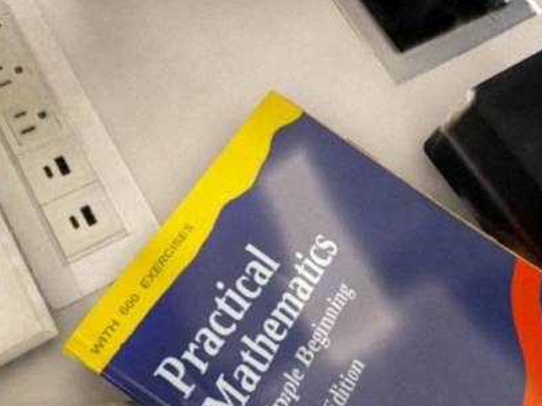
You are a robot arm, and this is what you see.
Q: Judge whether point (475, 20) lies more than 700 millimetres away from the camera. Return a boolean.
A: false
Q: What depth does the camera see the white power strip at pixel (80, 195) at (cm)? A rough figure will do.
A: 31 centimetres
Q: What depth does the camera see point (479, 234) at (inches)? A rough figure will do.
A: 11 inches
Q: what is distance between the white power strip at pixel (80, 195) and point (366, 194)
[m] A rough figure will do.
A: 0.18 metres
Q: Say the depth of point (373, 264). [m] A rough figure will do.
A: 0.27 metres
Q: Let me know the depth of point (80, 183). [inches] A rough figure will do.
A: 12 inches
